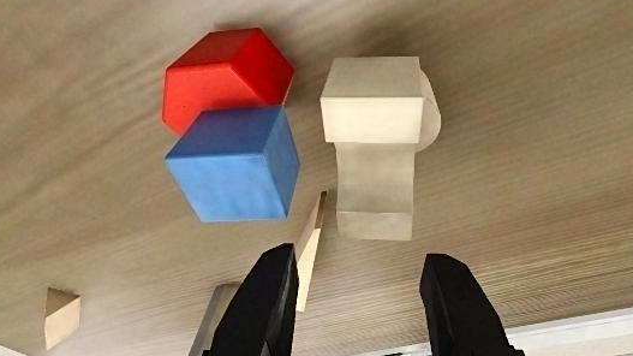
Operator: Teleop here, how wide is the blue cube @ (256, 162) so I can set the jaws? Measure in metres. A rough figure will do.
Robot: 0.04
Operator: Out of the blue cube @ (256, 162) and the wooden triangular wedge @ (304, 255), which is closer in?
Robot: blue cube
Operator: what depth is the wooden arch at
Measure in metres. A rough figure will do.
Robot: 0.10
